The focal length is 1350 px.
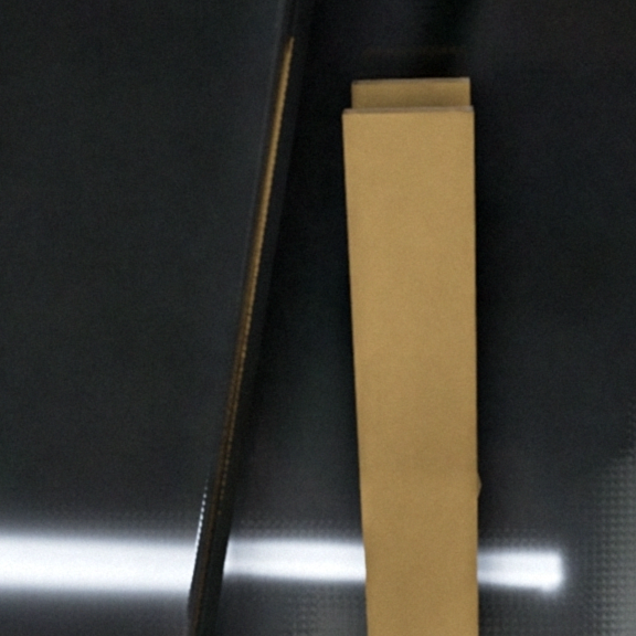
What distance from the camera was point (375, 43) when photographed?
4.83 inches

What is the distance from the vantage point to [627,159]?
12.4 centimetres

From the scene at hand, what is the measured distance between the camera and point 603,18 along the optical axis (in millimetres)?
120

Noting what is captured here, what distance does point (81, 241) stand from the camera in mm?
110

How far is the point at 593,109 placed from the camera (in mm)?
123

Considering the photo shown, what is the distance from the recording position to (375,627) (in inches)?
4.98

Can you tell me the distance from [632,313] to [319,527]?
1.54 inches

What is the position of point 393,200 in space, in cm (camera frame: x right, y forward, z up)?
(0.6, 11.1, 1.0)

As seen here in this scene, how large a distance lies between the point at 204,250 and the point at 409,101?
2.5 cm

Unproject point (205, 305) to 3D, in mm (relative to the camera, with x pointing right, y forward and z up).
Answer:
(-9, 111, 1)

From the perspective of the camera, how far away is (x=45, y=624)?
0.123 metres

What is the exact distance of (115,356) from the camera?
4.47 inches

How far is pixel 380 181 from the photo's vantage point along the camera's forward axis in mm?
110

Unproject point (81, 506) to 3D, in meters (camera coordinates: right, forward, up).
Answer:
(-0.021, 0.119, -0.016)

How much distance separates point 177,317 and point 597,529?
2.07 inches

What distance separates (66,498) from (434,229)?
4.0cm
